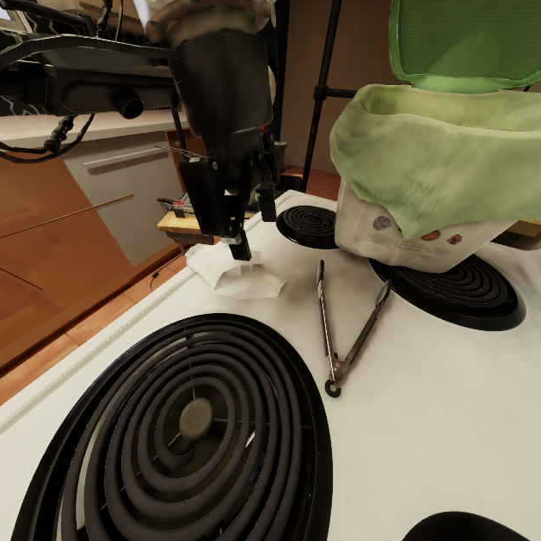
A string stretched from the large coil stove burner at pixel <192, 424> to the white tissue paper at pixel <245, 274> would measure 0.195 metres.
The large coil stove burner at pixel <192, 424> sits 0.163 metres from the camera.
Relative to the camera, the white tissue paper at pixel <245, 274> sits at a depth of 0.304 metres.
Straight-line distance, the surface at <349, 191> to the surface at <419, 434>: 0.304 metres.
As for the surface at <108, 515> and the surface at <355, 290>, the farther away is the surface at <355, 290>.
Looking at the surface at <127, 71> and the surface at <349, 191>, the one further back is the surface at <349, 191>.
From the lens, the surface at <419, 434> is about 0.172 metres away.
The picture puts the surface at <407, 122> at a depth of 0.190 metres.
